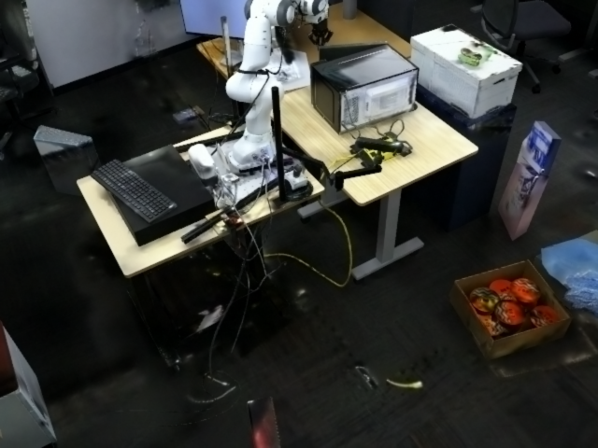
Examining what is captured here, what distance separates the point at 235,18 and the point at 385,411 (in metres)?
2.321

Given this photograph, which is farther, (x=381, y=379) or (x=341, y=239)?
(x=341, y=239)

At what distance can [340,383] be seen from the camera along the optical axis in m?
2.861

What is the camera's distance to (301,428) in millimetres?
2703

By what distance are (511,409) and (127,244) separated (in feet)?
6.230

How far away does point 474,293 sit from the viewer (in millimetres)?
3011

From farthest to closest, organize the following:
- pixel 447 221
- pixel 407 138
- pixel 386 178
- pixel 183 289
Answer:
pixel 447 221 > pixel 183 289 > pixel 407 138 > pixel 386 178

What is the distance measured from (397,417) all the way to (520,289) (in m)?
0.926

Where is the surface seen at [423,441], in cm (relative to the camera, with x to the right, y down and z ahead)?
(56.3, 98.1, 264.4)

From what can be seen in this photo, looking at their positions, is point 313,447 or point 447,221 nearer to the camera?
point 313,447

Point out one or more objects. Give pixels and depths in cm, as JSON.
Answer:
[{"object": "white storage box", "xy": [463, 95], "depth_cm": 300.1}, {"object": "emergency stop button box", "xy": [294, 183], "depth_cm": 249.2}, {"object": "keyboard", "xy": [149, 208], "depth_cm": 238.7}, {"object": "microwave oven", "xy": [378, 89], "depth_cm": 273.5}, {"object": "white box lid", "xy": [503, 66], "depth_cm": 292.7}]

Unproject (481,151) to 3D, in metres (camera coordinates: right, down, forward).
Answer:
(0.994, -0.394, 3.187)

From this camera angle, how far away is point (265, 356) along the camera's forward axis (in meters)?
2.982

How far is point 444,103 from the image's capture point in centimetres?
314.3

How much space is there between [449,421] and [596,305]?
928 millimetres

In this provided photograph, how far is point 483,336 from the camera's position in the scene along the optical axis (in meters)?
2.876

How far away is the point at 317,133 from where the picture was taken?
286.9 cm

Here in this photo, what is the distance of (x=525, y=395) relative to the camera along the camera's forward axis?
2.786m
